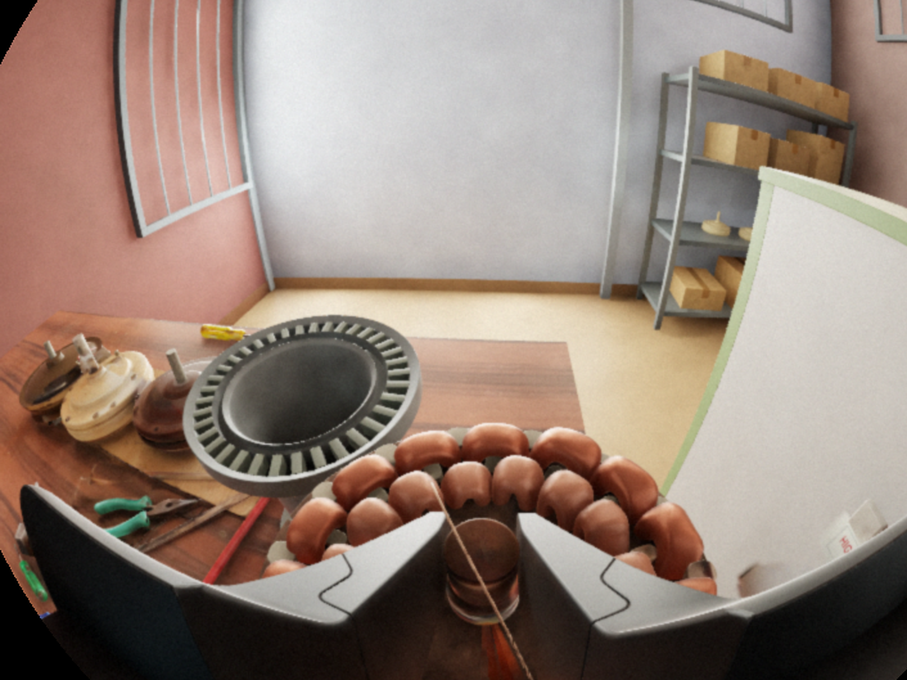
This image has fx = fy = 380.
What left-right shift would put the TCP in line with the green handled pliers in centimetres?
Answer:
37.4 left
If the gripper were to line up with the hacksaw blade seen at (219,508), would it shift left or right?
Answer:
left
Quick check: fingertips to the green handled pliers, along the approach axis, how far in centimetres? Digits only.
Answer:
14.8
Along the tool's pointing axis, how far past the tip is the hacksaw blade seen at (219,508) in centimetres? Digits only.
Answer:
20.8
